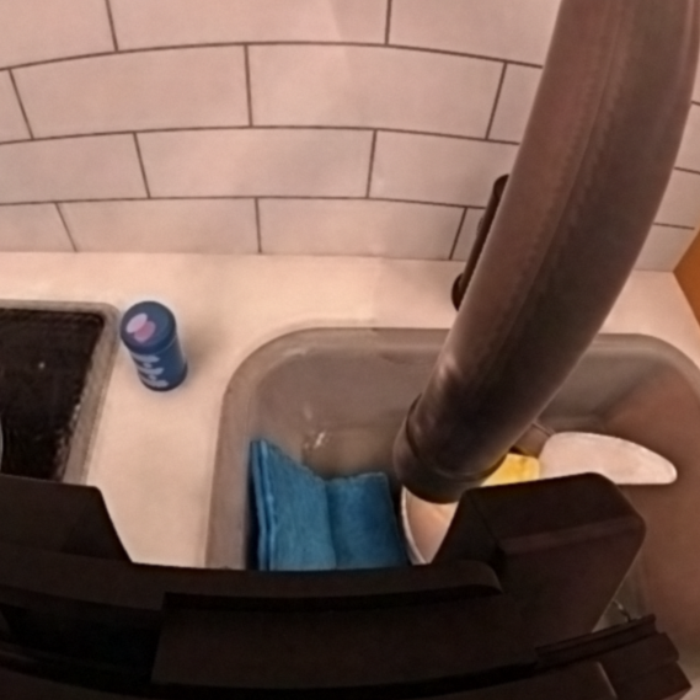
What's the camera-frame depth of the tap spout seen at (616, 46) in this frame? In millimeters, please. Approx. 44 millimeters.
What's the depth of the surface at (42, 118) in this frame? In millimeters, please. Approx. 167 millimeters.
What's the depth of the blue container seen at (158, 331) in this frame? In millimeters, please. Approx. 169 millimeters.
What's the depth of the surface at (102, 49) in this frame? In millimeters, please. Approx. 147 millimeters.
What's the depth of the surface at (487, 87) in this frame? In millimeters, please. Approx. 174 millimeters.
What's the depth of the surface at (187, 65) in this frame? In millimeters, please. Approx. 158 millimeters.
